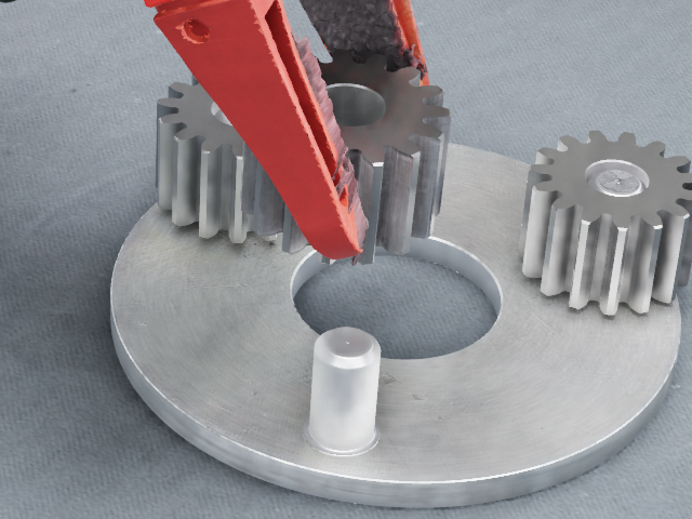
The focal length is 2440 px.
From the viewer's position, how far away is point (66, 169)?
0.64 m

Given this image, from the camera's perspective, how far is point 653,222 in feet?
1.88

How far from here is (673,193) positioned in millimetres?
582

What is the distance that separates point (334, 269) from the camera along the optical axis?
1.995 ft

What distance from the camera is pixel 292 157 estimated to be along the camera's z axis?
47.2 centimetres

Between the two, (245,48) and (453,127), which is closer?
(245,48)

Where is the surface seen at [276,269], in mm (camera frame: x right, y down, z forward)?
(-17, 2, 593)

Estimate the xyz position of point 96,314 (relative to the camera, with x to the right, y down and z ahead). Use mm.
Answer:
(-60, 13, 588)

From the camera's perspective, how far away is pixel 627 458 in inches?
21.89

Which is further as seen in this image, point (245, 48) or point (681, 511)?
point (681, 511)

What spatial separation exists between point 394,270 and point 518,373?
0.186 ft

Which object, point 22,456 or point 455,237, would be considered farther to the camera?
point 455,237

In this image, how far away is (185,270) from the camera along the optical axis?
0.59 m

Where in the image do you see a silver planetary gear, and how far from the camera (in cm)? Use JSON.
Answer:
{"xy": [559, 196], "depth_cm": 58.1}

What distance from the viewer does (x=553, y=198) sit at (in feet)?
1.91

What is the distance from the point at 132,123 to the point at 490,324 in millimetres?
123

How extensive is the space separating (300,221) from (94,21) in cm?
23.3
